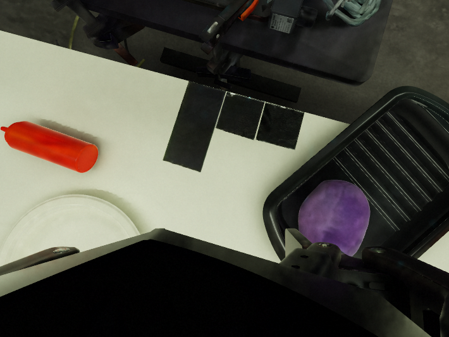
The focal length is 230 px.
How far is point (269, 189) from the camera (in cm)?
28.3
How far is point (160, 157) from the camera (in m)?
0.288
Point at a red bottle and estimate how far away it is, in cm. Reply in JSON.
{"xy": [38, 143], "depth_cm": 25.6}
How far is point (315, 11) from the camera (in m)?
0.311
